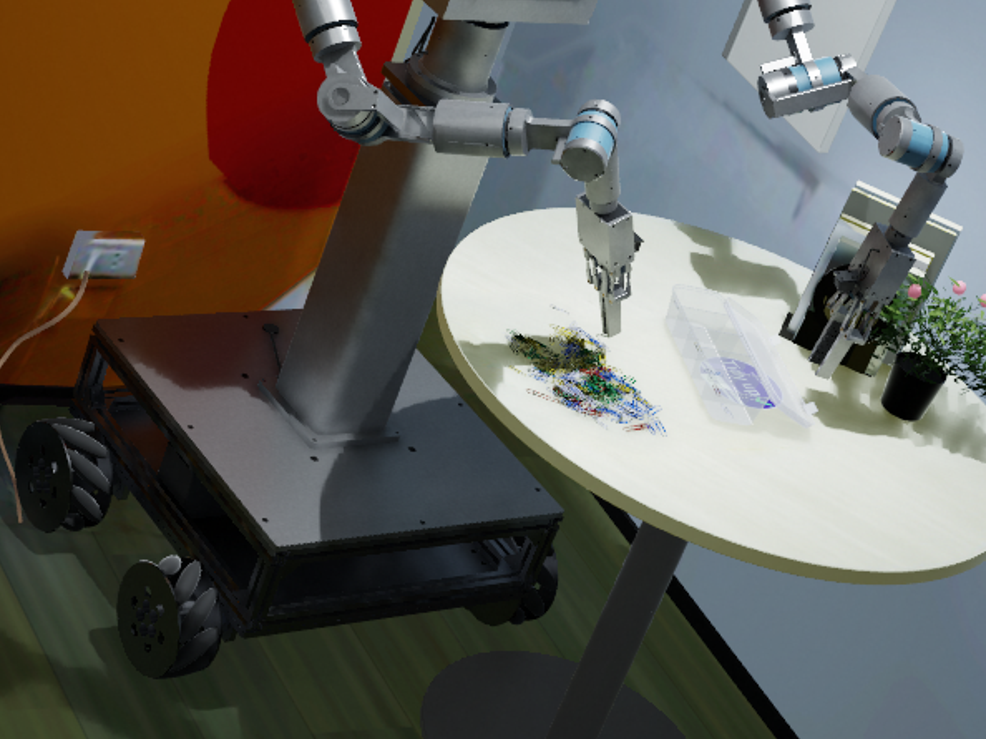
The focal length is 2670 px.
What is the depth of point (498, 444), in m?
4.302
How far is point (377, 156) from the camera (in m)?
3.943
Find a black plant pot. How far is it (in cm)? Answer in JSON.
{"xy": [907, 392], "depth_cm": 388.9}
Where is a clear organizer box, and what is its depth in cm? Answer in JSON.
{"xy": [727, 346], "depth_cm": 384.7}
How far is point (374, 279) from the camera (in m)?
3.977
